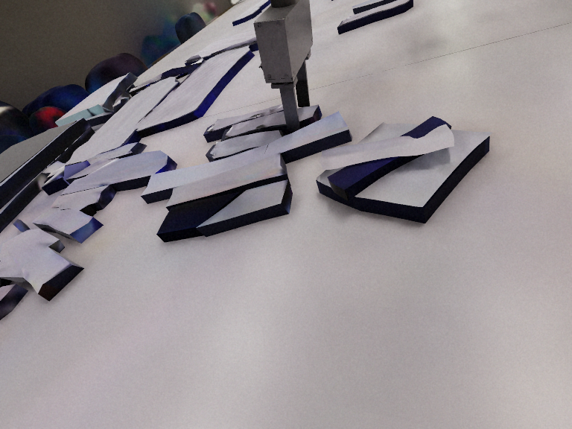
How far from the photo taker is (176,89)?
1117mm

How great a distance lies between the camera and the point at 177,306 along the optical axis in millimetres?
380

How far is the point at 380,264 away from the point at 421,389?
11.9cm

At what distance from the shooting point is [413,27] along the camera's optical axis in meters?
0.772

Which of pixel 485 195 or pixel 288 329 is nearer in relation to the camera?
pixel 288 329

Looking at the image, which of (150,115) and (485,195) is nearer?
(485,195)

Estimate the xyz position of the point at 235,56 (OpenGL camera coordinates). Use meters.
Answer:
(-0.186, 0.582, -1.154)

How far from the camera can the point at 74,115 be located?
51.63 inches

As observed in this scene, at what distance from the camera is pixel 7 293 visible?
50.7cm

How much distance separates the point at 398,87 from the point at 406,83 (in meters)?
0.018

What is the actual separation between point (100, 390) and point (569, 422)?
0.401m

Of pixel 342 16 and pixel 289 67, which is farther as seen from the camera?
pixel 342 16

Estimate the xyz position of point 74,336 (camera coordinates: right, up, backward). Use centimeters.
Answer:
(-27.7, -16.0, -40.9)

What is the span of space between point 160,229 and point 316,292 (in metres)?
0.282

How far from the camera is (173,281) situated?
416 millimetres

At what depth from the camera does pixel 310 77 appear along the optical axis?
784mm

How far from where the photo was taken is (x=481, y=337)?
0.785 feet

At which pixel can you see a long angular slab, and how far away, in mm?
(158, 192), 581 mm
